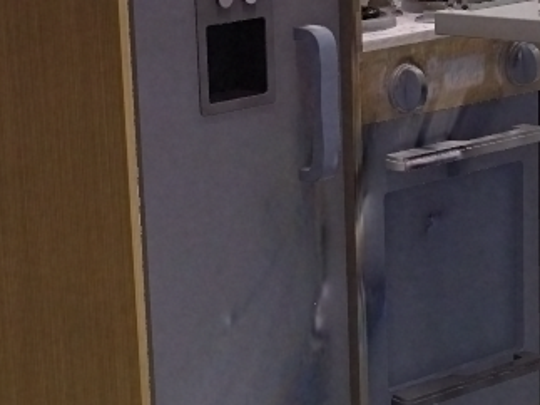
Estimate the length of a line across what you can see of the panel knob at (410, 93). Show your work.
True size ≈ 4.9 cm
Opposite edges: (410, 65), (410, 110)
Size in the image = 110 - 65 = 45 px
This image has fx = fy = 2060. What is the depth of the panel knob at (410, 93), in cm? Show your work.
Depth = focal length × true size / size in the image = 2060 × 4.9 / 45 = 224.3 cm
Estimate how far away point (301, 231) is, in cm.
226.9
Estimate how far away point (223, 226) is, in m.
2.193
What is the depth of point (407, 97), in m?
2.307
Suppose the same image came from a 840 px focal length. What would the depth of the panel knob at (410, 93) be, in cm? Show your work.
Depth = focal length × true size / size in the image = 840 × 4.9 / 45 = 91.5 cm
